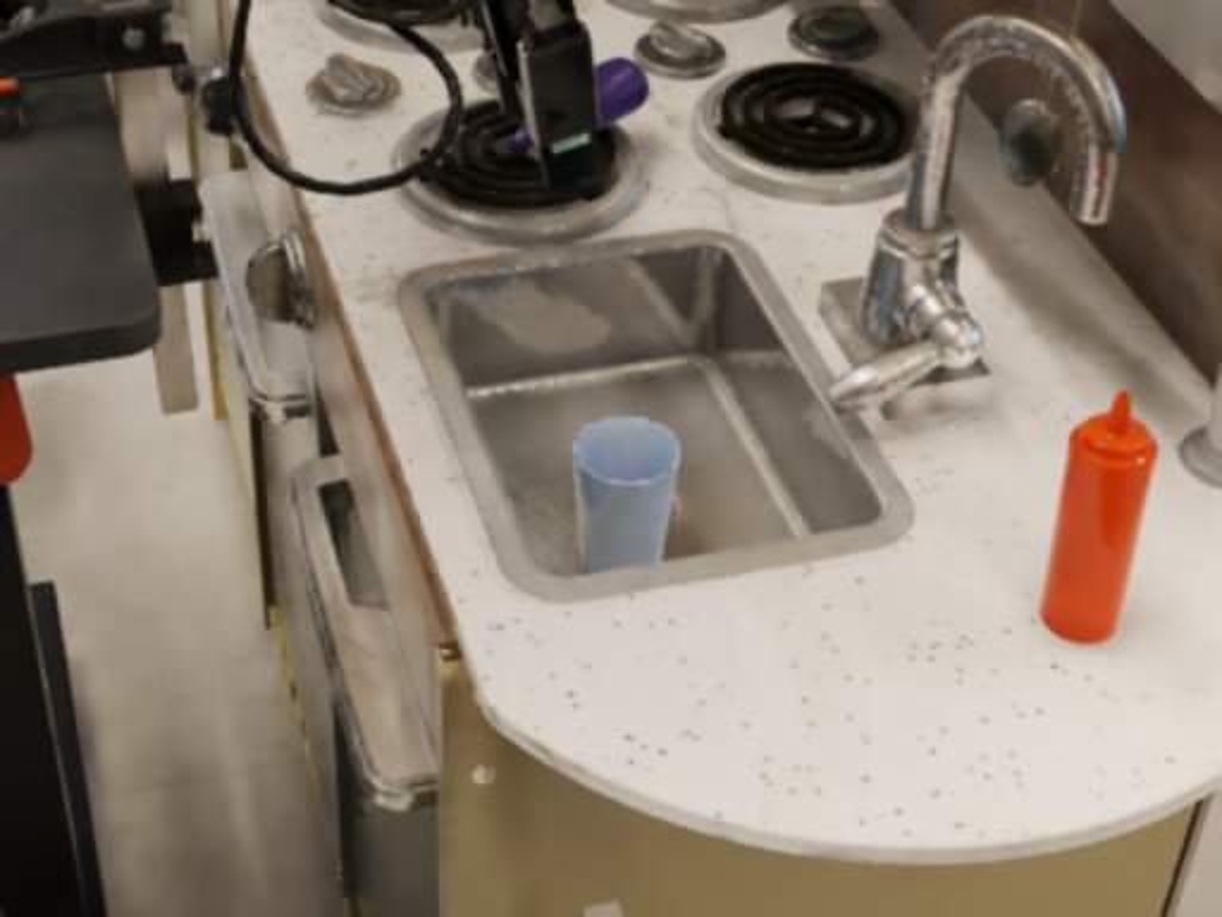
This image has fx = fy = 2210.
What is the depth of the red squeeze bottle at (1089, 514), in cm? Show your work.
Actual size ≈ 3.4 cm
Edge pixels: (1057, 507), (1142, 526)
Size in the image = √((1142 − 1057)² + (526 − 507)²) = 87 px
Depth = focal length × actual size / size in the image = 2210 × 3.4 / 87 = 86.4 cm
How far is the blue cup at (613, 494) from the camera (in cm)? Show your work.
Actual size ≈ 4.4 cm
Edge pixels: (575, 494), (672, 494)
Size in the image = 672 − 575 = 97 px
Depth = focal length × actual size / size in the image = 2210 × 4.4 / 97 = 100.2 cm
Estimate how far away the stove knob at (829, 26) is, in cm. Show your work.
Actual size ≈ 4.1 cm
Edge pixels: (800, 26), (868, 26)
Size in the image = 868 − 800 = 68 px
Depth = focal length × actual size / size in the image = 2210 × 4.1 / 68 = 133.2 cm
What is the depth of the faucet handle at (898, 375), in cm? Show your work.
Actual size ≈ 6.5 cm
Edge pixels: (861, 410), (967, 313)
Size in the image = √((967 − 861)² + (410 − 313)²) = 144 px
Depth = focal length × actual size / size in the image = 2210 × 6.5 / 144 = 99.8 cm
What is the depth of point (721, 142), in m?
1.176
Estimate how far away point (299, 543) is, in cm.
113.2
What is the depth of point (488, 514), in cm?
95.2
